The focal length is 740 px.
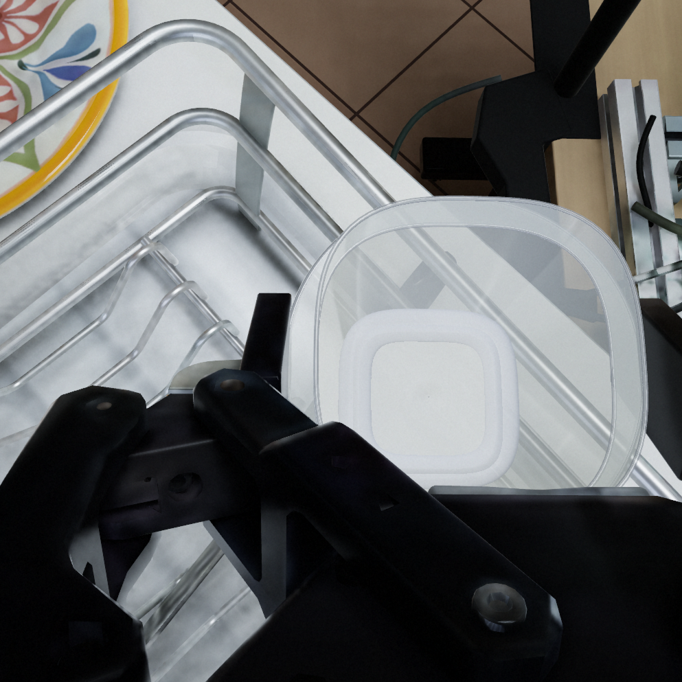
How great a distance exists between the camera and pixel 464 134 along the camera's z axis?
142.7cm

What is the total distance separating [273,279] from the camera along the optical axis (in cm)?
38.5

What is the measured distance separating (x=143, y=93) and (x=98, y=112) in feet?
0.112

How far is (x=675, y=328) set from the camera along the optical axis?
0.143 metres

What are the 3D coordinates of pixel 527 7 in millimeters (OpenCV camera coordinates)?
(379, -679, 1500)

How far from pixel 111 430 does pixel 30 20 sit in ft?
1.288

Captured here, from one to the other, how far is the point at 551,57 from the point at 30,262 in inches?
19.52

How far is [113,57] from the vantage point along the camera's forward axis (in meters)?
0.272

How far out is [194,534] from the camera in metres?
0.355

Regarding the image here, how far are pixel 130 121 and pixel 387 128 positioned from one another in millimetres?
1070

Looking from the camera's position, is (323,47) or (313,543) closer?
(313,543)

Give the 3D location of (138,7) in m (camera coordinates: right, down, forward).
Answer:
(-0.117, -0.193, 0.426)

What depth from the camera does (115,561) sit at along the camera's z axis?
11.1 cm

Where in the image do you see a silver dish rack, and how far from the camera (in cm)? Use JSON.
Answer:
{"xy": [155, 38], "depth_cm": 27.6}

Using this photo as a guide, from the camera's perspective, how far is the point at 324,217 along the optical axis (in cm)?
30.6

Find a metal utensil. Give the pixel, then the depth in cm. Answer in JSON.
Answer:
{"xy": [152, 630], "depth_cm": 30.3}

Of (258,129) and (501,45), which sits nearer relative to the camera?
(258,129)

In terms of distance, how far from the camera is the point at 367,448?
0.093 m

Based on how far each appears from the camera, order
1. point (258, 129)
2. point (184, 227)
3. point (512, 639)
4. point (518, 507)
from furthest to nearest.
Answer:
point (184, 227) → point (258, 129) → point (518, 507) → point (512, 639)
